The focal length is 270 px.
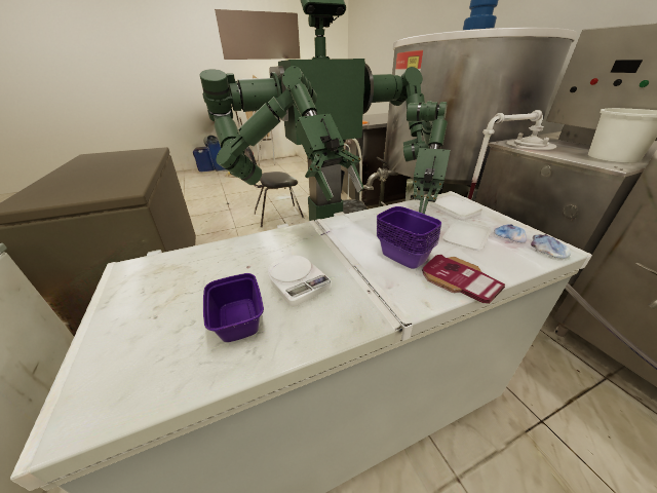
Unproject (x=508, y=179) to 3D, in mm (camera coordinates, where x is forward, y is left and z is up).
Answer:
(1580, -1047, 391)

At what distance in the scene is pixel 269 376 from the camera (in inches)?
21.15

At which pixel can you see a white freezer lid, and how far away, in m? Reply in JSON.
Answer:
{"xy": [165, 354], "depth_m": 0.584}

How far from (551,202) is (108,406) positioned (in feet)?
6.157

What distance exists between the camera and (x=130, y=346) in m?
0.604

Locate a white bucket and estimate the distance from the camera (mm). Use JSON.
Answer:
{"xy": [627, 142], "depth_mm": 1186}

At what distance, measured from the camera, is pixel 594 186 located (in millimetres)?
1233

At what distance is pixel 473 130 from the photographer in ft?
5.669

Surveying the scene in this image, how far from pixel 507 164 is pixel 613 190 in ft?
1.615

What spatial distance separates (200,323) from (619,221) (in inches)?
70.30

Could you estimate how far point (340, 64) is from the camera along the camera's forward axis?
1010mm

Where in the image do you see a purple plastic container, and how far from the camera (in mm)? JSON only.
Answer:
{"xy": [226, 318], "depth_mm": 661}

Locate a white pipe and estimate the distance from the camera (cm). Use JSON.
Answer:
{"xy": [499, 118], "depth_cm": 132.8}

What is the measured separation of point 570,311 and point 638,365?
1.080 ft

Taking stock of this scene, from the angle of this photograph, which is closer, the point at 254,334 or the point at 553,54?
the point at 254,334

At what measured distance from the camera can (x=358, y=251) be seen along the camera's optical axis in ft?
2.961

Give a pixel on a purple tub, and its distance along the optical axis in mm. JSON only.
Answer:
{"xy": [424, 224], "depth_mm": 821}

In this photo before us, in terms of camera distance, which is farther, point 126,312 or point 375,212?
point 375,212

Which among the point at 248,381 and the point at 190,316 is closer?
the point at 248,381

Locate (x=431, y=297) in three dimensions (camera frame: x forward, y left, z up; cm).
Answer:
(71.2, -27.0, -13.3)

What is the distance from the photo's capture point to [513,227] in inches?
37.05

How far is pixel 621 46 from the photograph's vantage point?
126.3 centimetres

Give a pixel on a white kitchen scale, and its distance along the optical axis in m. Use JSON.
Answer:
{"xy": [295, 287], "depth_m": 0.718}
